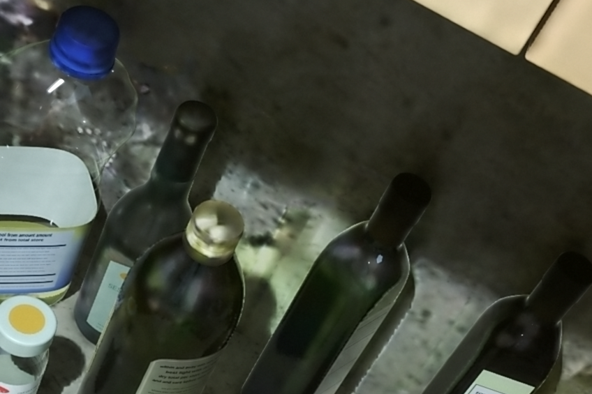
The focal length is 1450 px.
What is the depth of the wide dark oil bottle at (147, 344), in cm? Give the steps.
Physical size ≈ 8.1 cm
Edge pixels: (104, 325), (211, 374)
Size in pixels = sqrt((211 - 104)^2 + (374 - 325)^2) = 118 px
Depth = focal length * physical size / size in pixels = 1450 * 8.1 / 118 = 99.5 cm
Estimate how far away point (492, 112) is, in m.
0.968
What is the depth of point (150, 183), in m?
1.025
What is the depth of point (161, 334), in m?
0.955
